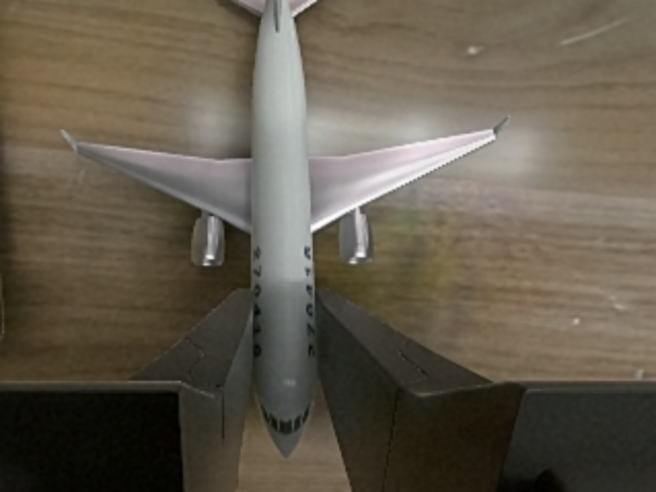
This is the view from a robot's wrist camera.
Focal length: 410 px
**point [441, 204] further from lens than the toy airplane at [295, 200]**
Yes.

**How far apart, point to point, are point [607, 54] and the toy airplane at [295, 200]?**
125 mm.

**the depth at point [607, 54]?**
159 mm.

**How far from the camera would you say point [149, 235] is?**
137 mm.

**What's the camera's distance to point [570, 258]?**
170 mm.

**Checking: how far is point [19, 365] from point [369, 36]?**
171 mm.

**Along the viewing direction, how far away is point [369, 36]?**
142 mm.

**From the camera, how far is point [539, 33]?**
153 mm.

